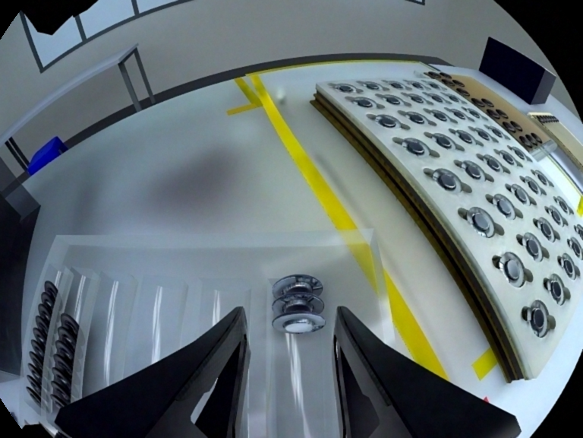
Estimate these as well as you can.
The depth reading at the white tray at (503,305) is 4.4 inches.
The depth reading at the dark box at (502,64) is 18.6 inches.
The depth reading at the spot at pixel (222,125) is 11.6 inches.
